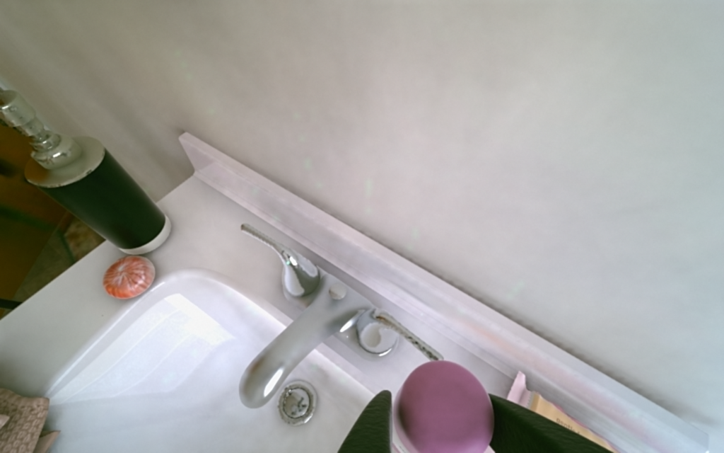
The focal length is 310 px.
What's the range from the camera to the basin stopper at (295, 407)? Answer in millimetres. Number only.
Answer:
409
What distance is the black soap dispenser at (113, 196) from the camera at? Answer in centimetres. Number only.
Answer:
31.5
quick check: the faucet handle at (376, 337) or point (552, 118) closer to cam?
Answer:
point (552, 118)
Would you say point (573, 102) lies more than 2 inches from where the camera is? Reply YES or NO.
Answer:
YES
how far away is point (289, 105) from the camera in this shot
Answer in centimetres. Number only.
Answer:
25.2
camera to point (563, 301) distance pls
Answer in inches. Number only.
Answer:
9.2
